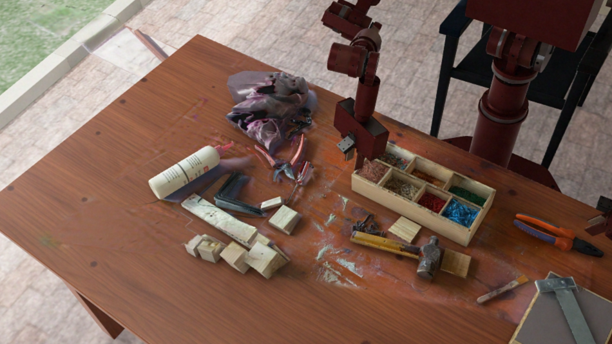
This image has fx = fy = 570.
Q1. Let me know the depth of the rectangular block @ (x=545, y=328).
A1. 1.13 m

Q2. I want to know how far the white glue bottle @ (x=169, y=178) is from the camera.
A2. 1.44 m

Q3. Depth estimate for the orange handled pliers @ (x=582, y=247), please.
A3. 1.29 m

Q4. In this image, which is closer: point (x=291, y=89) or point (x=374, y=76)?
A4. point (x=374, y=76)

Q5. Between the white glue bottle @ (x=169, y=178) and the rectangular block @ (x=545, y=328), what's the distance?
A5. 0.92 m

